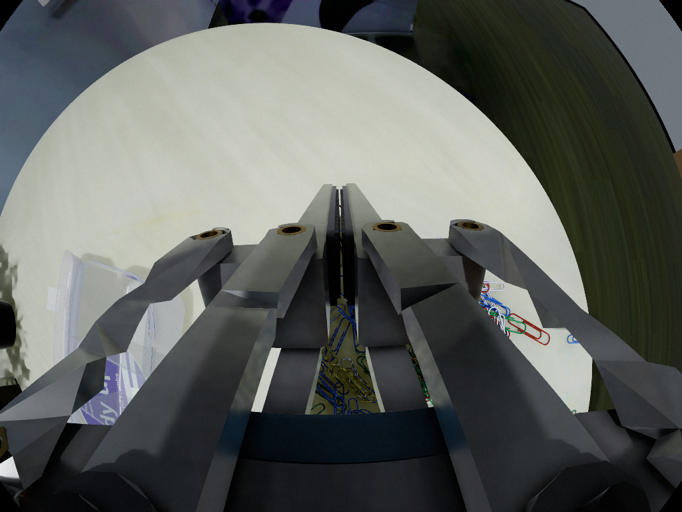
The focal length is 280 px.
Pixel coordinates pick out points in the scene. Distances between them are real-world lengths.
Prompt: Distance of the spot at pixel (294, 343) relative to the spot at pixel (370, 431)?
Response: Approx. 1.7 in

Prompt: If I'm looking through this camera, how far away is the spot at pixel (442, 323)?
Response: Approx. 1.1 in

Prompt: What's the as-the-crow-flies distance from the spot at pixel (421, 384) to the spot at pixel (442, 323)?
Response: Approx. 6.2 in

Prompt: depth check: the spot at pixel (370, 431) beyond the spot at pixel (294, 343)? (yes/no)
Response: No

